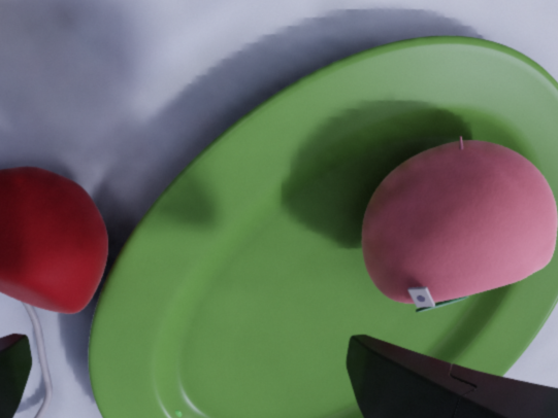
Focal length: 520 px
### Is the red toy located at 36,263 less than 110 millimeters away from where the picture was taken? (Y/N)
N.

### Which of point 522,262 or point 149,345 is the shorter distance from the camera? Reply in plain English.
Point 522,262 is nearer the lens.

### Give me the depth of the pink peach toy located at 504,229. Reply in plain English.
Somewhere near 136 millimeters.

